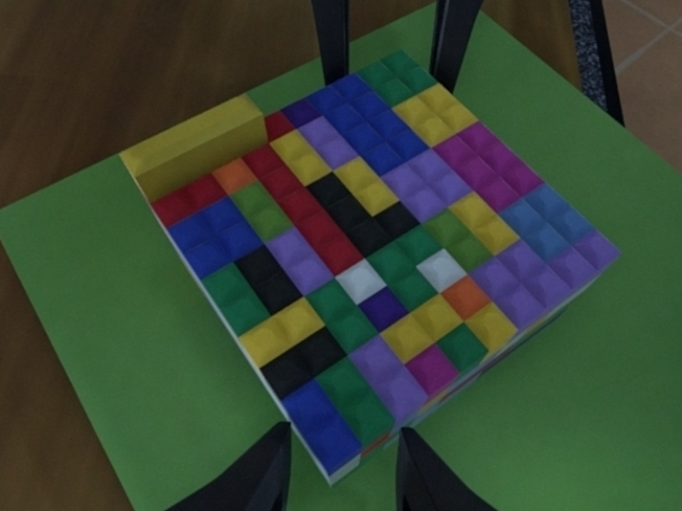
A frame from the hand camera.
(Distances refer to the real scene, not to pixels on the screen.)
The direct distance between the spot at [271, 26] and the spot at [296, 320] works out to 19.2 cm.
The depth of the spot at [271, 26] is 24.9 cm.
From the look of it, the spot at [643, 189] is 16.7 cm from the camera.
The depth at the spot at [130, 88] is 22.8 cm.
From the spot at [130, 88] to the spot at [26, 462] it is 15.6 cm.
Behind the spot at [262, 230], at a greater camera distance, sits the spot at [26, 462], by 3.7 cm.
